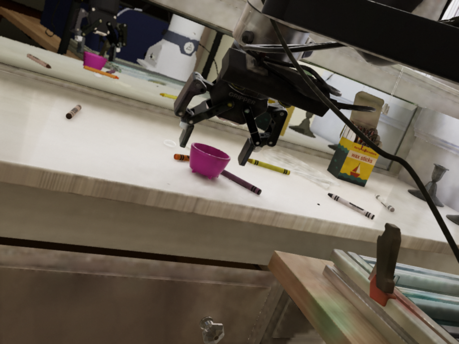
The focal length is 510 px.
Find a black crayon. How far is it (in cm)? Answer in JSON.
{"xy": [339, 199], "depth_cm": 88.2}
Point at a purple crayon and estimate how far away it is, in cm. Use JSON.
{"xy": [229, 174], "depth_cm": 75.8}
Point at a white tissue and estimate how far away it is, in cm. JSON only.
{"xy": [273, 157], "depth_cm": 103.7}
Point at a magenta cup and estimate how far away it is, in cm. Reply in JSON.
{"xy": [211, 161], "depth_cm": 70.4}
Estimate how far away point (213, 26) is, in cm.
103.5
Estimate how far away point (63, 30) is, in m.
0.910
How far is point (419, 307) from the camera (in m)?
0.562
